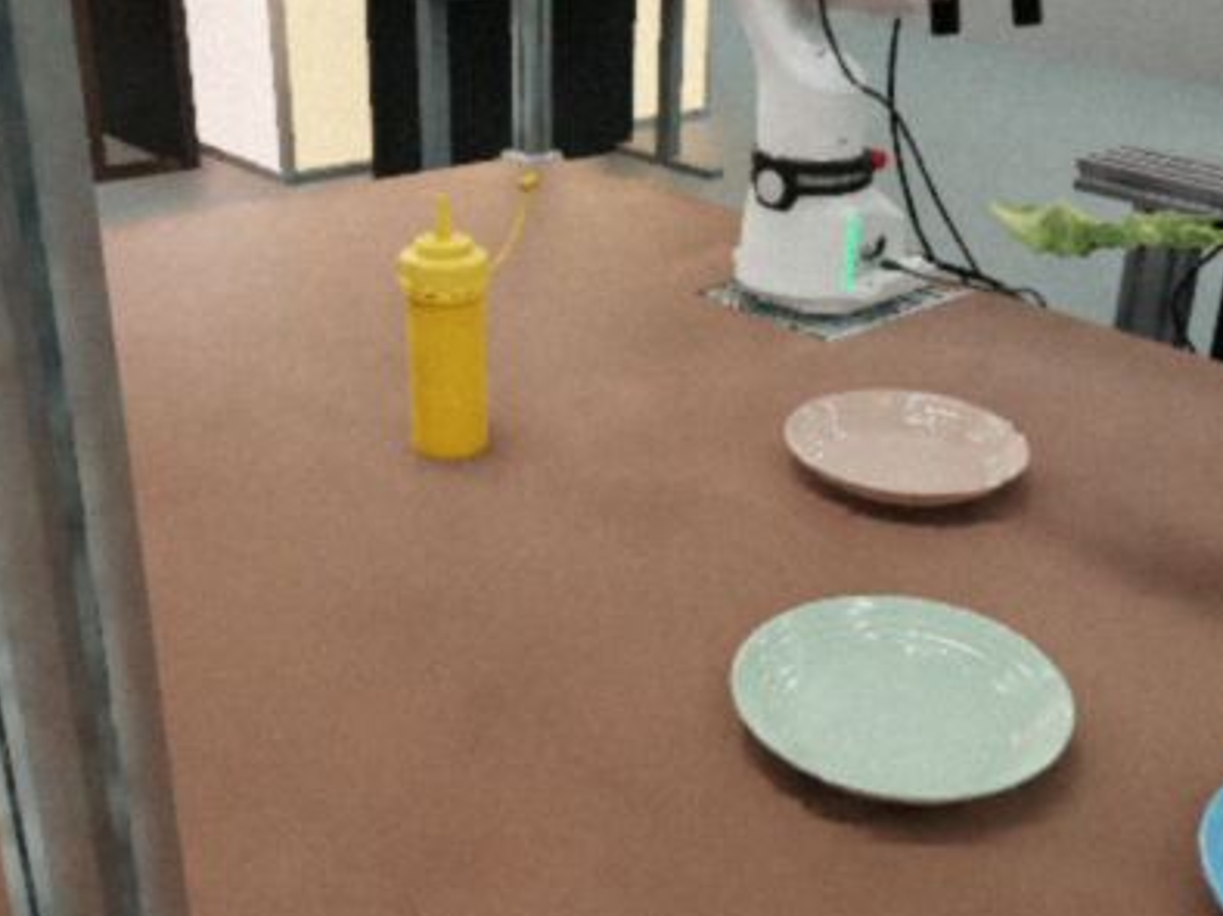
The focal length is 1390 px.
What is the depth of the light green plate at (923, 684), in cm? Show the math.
Actual size ≈ 19.4 cm
Opposite edges: (735, 700), (1070, 700)
Size in the image = 1070 - 735 = 335 px
Depth = focal length · actual size / size in the image = 1390 · 19.4 / 335 = 80.5 cm
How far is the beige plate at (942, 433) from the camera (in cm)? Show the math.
Actual size ≈ 19.1 cm
Opposite edges: (791, 448), (1026, 448)
Size in the image = 1026 - 791 = 235 px
Depth = focal length · actual size / size in the image = 1390 · 19.1 / 235 = 113.0 cm
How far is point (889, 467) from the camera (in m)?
1.130
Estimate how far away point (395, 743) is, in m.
0.774
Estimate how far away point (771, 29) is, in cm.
136.6
